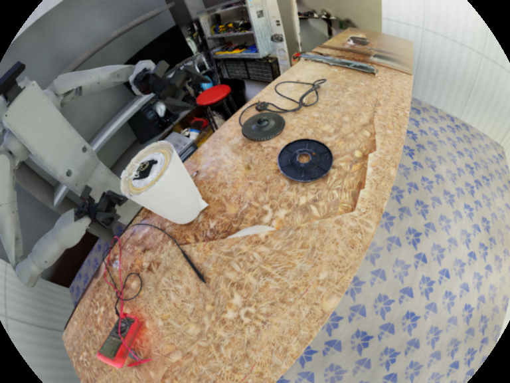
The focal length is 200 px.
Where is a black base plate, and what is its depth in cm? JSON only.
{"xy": [318, 165], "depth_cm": 52.7}
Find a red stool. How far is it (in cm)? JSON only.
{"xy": [204, 101], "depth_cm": 149.0}
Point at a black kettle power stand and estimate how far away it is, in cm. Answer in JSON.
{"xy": [260, 127], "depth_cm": 65.9}
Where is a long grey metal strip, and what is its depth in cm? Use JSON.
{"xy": [353, 67], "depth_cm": 77.2}
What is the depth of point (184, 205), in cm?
46.7
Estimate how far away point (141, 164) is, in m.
0.420
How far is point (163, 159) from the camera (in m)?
0.410
